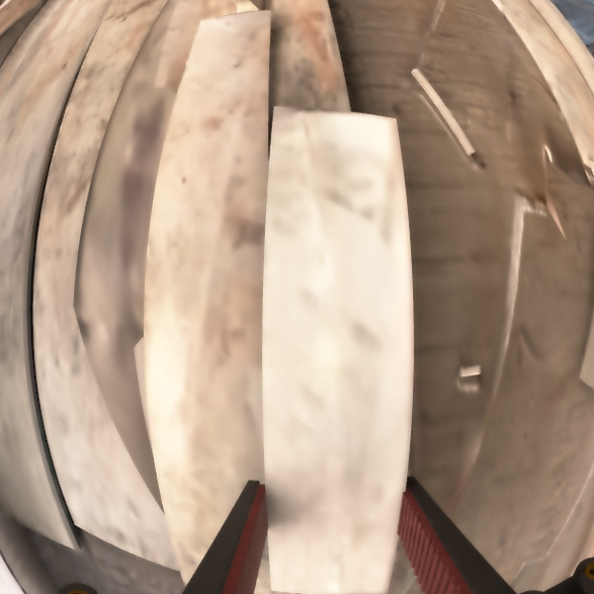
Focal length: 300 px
the wood strip seen at (197, 11) separation from fingertips	12.2 inches
